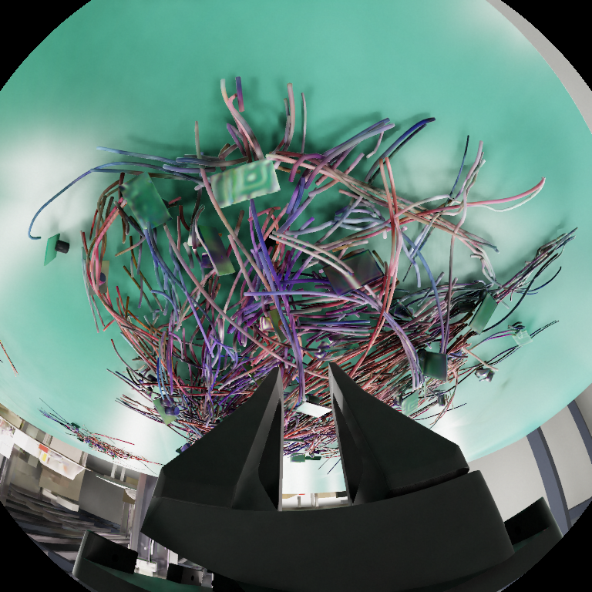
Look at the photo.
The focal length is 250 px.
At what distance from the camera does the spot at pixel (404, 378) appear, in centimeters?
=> about 15.1cm
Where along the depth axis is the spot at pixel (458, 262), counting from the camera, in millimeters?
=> about 125mm
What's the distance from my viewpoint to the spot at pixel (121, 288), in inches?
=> about 5.0in
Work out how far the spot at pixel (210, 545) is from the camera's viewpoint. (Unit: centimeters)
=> about 2.7cm
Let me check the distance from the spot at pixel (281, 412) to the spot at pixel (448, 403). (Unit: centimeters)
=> about 20.6cm
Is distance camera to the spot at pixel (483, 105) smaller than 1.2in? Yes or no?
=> no
